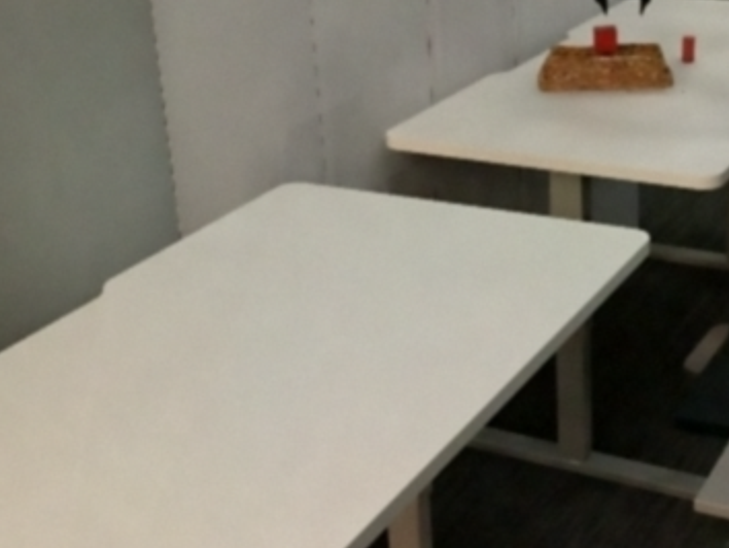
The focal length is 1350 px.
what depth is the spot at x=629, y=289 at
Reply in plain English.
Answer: Measured from the camera, the spot at x=629, y=289 is 3.71 m away.
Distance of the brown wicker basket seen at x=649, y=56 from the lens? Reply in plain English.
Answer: Measured from the camera, the brown wicker basket seen at x=649, y=56 is 2.84 m away.
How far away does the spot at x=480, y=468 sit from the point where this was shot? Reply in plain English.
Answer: From the viewpoint of this photo, the spot at x=480, y=468 is 2.93 m away.
